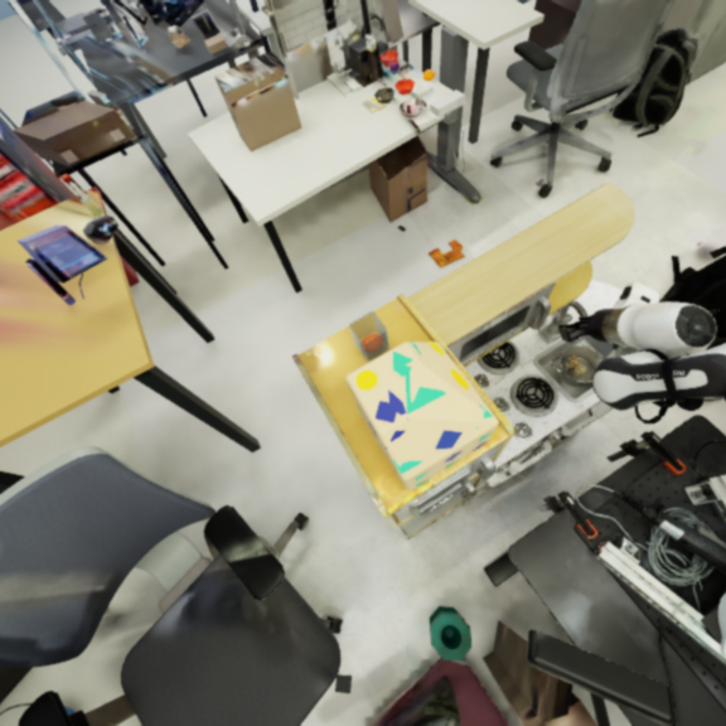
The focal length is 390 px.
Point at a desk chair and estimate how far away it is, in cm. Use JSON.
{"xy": [596, 54], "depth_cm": 171.0}
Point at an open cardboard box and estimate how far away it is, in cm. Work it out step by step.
Position in the image: (245, 96)
Endpoints: (230, 114), (291, 88)
Span in pixels = √((291 − 230)² + (114 − 88)²) = 66 px
True span ≈ 30.7 cm
Depth = focal length × true span / span in pixels = 390 × 30.7 / 66 = 181.4 cm
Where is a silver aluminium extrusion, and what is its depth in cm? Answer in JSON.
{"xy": [658, 598], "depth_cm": 77.9}
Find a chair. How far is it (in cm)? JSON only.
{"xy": [14, 603], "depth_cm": 88.5}
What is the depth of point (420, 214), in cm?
236.2
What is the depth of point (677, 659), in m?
0.773
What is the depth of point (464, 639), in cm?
123.5
